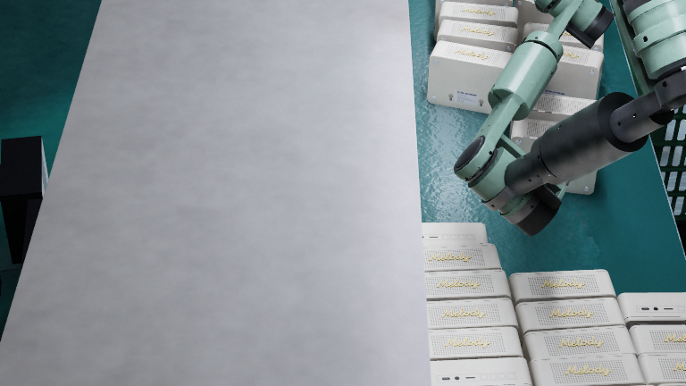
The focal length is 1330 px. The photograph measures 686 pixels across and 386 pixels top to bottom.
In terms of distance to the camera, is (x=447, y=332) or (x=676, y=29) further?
(x=447, y=332)

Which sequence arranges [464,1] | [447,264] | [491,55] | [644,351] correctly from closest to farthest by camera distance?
[644,351]
[447,264]
[491,55]
[464,1]

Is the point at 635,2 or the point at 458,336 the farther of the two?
the point at 458,336

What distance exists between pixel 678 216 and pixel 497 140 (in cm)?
87.3

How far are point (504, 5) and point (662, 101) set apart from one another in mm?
1035

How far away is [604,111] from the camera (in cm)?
152.8

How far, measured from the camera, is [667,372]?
1.686 metres

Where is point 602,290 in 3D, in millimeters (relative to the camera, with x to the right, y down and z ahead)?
(353, 133, 1805)

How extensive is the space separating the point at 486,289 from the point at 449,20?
70.5cm

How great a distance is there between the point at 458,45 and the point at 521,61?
50.3 centimetres

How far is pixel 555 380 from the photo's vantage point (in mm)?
1674

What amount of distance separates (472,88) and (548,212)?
1.923ft

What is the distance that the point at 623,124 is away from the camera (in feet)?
4.945

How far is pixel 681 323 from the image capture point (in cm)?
176.9

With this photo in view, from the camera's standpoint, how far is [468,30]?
232.9 centimetres

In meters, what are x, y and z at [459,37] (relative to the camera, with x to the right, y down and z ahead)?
(0.203, -0.270, 2.318)

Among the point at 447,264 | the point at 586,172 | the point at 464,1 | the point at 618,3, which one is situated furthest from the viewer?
the point at 464,1

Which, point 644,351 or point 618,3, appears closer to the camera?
point 618,3

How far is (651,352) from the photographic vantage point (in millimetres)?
1714

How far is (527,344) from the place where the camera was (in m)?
1.730

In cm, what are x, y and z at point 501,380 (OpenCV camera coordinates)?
(20.0, 23.6, 167.3)

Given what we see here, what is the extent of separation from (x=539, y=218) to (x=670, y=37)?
0.401 m

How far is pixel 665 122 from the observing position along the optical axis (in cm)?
147.9
